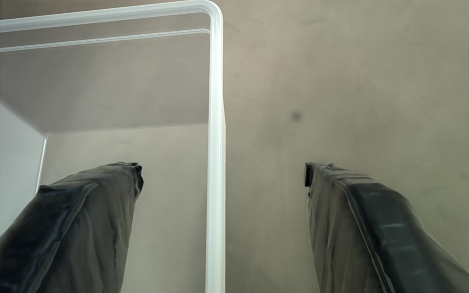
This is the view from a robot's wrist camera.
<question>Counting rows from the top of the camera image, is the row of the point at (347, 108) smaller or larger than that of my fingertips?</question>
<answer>smaller</answer>
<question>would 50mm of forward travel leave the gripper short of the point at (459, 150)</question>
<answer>no</answer>
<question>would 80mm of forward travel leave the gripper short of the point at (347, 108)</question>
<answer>no</answer>
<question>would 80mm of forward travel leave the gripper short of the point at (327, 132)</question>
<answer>no</answer>
